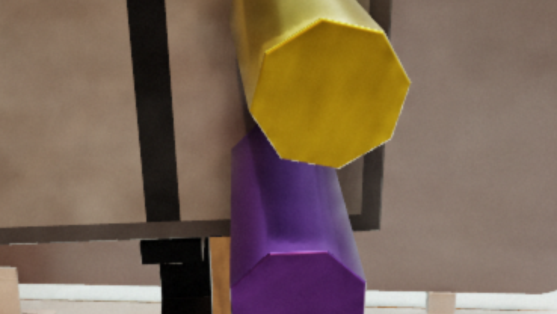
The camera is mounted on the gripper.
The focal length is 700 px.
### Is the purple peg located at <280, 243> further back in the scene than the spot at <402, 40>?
no

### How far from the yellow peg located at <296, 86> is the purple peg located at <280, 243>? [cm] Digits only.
1.4

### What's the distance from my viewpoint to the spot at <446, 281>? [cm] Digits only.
53.2

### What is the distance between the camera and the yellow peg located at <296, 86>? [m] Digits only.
0.050

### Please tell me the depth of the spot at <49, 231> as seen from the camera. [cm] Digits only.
8.3

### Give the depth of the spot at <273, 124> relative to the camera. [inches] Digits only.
2.0

